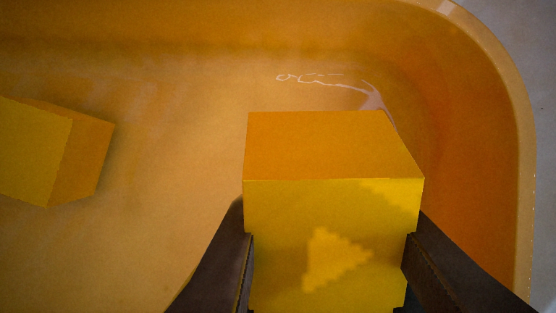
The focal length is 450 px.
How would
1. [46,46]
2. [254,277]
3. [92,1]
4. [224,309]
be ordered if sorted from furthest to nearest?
[46,46]
[92,1]
[254,277]
[224,309]

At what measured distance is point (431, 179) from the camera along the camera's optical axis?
188 millimetres

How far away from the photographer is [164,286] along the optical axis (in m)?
0.197

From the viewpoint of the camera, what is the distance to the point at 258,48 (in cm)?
18.6

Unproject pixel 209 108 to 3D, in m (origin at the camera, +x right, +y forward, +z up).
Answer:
(-0.030, 0.194, 0.021)

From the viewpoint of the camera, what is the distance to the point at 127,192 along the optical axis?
0.196 m

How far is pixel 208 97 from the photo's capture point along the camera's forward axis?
0.194 meters

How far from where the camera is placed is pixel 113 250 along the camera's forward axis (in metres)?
0.196

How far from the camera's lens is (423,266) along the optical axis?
7.5cm

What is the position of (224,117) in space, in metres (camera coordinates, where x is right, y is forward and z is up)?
(-0.023, 0.194, 0.017)

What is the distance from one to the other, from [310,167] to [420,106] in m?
0.122

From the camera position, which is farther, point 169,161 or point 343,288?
point 169,161

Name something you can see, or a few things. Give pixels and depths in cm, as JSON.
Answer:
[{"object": "yellow toy brick", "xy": [66, 146], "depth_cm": 15.3}]

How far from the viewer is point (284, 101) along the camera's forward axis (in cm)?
19.4

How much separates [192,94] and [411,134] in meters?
0.096

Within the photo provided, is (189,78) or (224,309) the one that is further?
(189,78)

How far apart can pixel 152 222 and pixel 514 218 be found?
141mm
